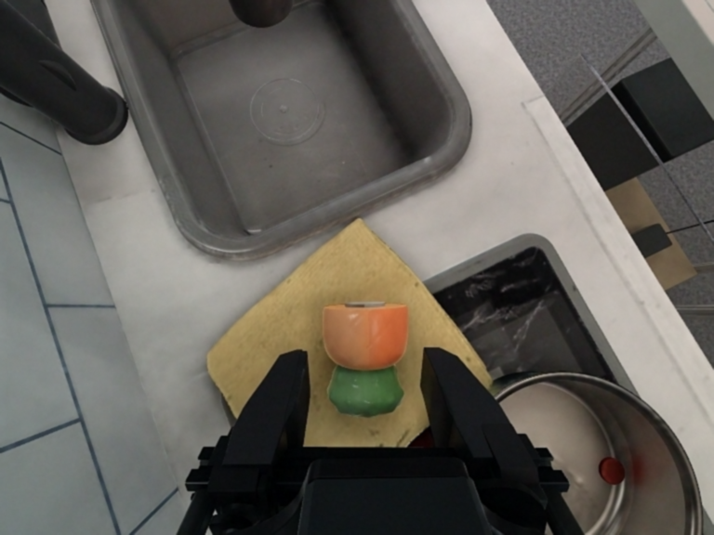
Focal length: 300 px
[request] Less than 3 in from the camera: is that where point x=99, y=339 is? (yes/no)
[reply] No
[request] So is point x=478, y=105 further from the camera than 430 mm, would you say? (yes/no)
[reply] No
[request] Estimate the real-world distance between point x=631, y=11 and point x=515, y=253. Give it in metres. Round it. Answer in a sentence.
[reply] The estimated distance from point x=515, y=253 to point x=631, y=11 is 1.34 m.
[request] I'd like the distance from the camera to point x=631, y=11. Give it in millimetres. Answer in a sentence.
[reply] Looking through the camera, point x=631, y=11 is about 923 mm away.
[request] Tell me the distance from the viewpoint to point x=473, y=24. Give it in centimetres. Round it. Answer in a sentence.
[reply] From the viewpoint of this photo, point x=473, y=24 is 19 cm away.
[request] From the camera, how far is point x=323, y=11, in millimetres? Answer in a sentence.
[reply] From the viewpoint of this photo, point x=323, y=11 is 261 mm away.
